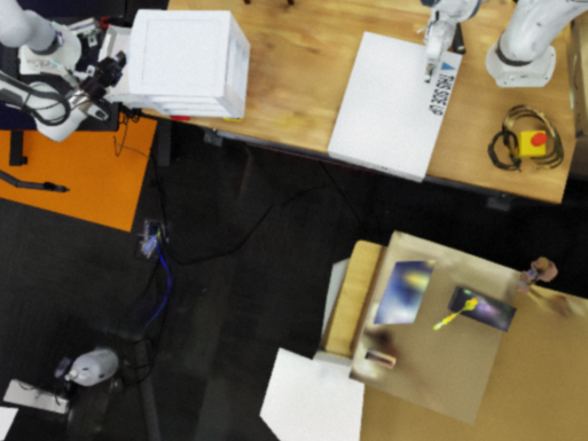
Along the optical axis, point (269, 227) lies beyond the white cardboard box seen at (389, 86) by 0.87 m.
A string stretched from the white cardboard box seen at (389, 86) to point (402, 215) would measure 0.91 m.
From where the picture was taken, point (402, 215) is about 2.51 m away.
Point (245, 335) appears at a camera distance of 2.59 m.
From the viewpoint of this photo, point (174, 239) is 2.68 m away.
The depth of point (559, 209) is 2.41 m.
